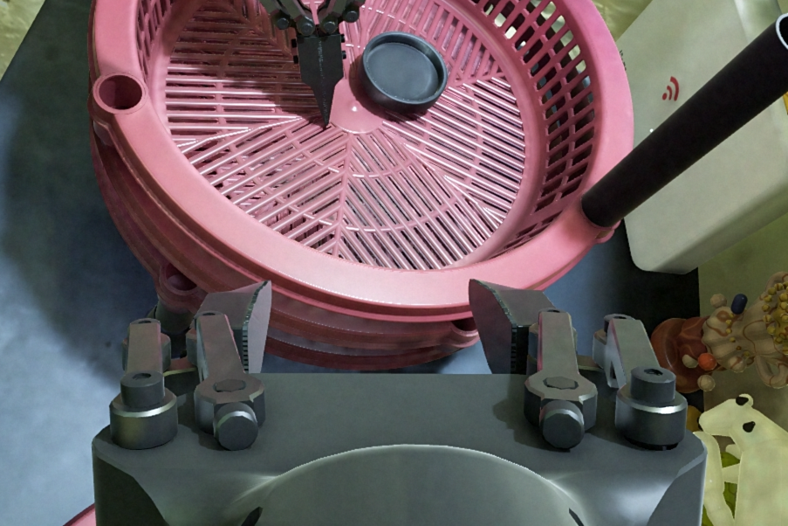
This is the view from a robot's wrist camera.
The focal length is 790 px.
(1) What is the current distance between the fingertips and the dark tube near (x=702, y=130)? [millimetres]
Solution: 186 millimeters in a straight line.
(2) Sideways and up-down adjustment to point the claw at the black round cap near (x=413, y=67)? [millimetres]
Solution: 37 millimeters to the right and 60 millimeters up, then it's aligned.
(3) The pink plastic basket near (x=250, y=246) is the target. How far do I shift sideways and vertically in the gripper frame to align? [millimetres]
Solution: To line the gripper up with the pink plastic basket near (x=250, y=246) in its own frame, it should move 50 millimeters to the left and 17 millimeters down.
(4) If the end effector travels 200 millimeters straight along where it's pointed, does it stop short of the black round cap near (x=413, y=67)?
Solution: Yes.
